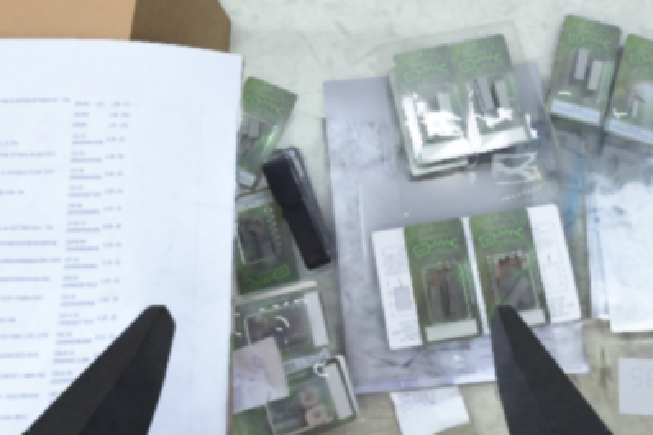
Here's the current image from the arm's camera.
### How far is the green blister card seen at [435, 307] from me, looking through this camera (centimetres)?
36.0 cm

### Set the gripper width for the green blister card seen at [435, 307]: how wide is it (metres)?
0.055 m

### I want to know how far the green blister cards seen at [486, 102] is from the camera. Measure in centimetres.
37.2 cm

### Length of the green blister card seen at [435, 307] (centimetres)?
10.6 cm

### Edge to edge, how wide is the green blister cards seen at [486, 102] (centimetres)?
14.3 cm

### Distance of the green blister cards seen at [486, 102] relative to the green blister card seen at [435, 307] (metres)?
0.184 m

